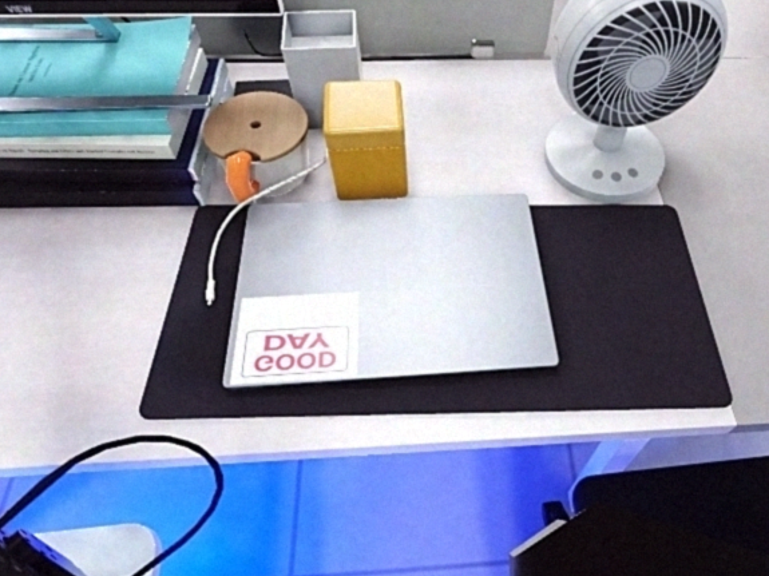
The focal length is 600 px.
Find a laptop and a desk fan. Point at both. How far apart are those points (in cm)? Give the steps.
Laptop: at (363, 296), depth ≈ 65.5 cm
Desk fan: at (643, 42), depth ≈ 61.3 cm
Offset across the image ≈ 39.5 cm
Depth offset = 65.5 - 61.3 = 4.2 cm
Distance = √(offset across the image² + depth offset²) = √(39.5² + 4.2²) = 39.7 cm
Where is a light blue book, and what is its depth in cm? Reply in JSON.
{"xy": [91, 67], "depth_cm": 72.5}
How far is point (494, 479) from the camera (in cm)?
131.1
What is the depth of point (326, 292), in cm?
65.6
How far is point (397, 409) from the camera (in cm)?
59.8
